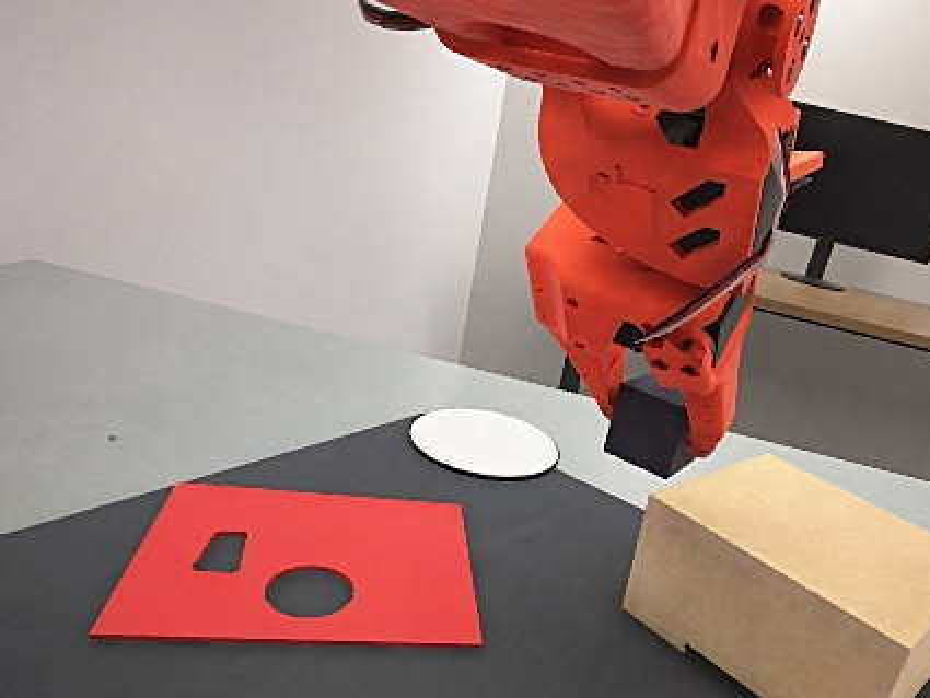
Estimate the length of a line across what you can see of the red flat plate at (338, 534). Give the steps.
Actual size ≈ 15.0 cm
Edge pixels: (131, 561), (470, 569)
Size in pixels = √((470 - 131)² + (569 - 561)²) = 339 px
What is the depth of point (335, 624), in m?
0.296
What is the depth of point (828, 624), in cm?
27.5
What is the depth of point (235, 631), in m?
0.280
